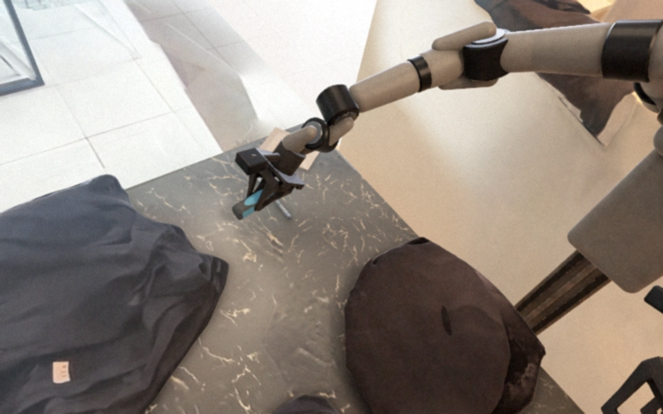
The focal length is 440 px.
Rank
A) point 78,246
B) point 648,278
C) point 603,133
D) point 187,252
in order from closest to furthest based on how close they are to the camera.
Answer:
1. point 78,246
2. point 187,252
3. point 648,278
4. point 603,133

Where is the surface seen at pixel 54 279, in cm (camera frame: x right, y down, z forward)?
(-42.5, 11.1, 67.9)

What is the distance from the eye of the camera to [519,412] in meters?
0.740

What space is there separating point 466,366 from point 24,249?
74.0 centimetres

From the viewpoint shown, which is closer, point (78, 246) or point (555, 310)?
point (78, 246)

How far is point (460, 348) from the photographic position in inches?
29.42

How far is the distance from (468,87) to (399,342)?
0.478 m

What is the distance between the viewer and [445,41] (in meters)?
0.776

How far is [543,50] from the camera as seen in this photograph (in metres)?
0.713

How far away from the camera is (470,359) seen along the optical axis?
29.00 inches

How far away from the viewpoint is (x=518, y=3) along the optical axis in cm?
124.9

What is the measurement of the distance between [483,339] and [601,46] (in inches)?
19.66

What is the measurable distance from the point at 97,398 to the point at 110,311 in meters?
0.124

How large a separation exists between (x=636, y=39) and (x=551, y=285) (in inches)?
28.09

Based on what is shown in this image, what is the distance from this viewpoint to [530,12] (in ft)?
4.051

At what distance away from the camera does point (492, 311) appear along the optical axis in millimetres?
799

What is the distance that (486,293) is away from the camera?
821 mm

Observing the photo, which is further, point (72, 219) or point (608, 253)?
point (608, 253)

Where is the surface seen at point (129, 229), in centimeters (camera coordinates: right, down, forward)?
(-34.0, 3.9, 74.5)

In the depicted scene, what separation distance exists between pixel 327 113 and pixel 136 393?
1.731ft

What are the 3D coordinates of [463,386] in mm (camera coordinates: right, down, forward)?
(209, 286, 704)

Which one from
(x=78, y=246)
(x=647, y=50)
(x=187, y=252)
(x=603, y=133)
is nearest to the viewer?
(x=647, y=50)
